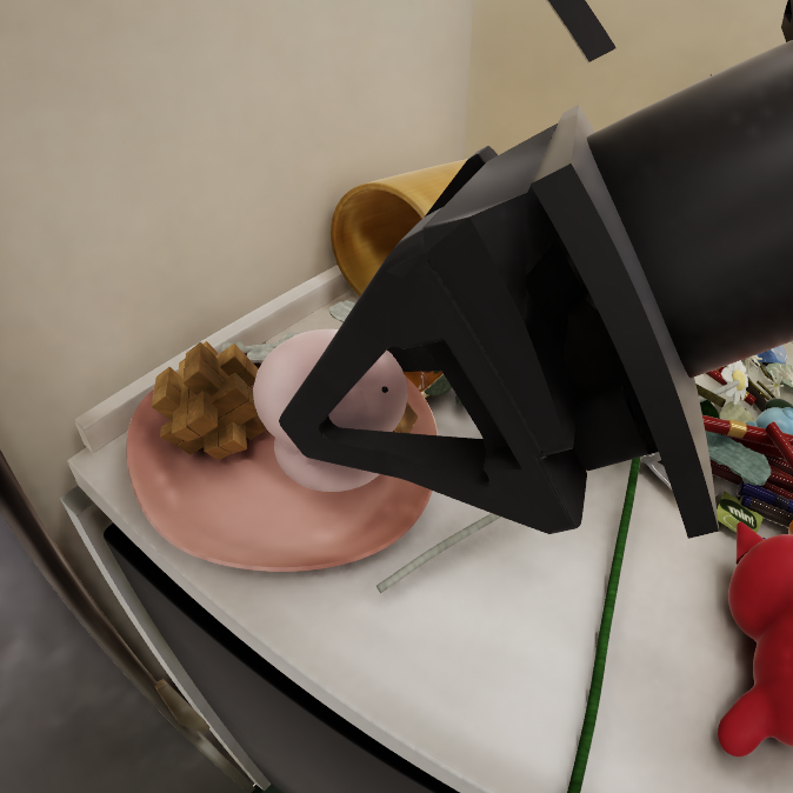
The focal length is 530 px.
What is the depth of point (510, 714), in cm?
16.1
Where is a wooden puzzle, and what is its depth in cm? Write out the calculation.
Location: (220, 391)
Endpoints: (199, 342), (213, 457)
Span in pixels = sqrt((213 - 199)^2 + (457 - 342)^2) = 116 px
Actual span ≈ 5.6 cm
Distance from the camera = focal length * actual span / span in pixels = 530 * 5.6 / 116 = 25.6 cm
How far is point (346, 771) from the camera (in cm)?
25.1
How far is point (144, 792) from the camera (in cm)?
45.9
